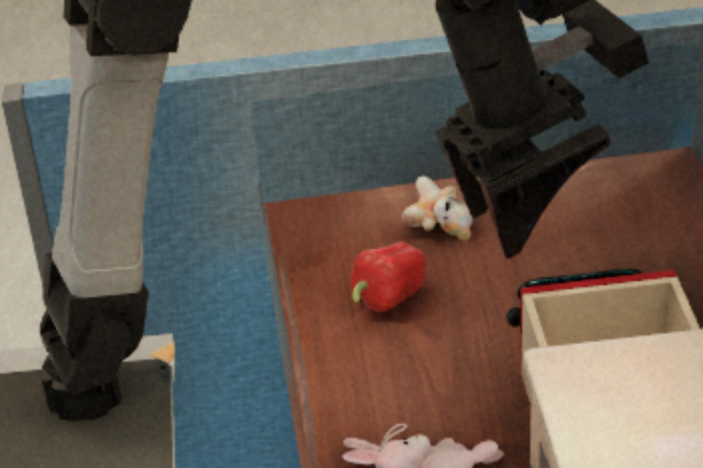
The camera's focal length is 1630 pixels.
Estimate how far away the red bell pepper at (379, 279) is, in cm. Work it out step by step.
Actual size: about 6.7 cm
Edges: (351, 287), (425, 267)
Size in the image = sqrt((425 - 351)^2 + (287 - 267)^2) = 77 px
Depth = focal length * actual size / size in the image = 1630 * 6.7 / 77 = 141.8 cm
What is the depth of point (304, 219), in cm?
149.7
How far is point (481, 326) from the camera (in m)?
1.348
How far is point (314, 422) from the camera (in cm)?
128.5
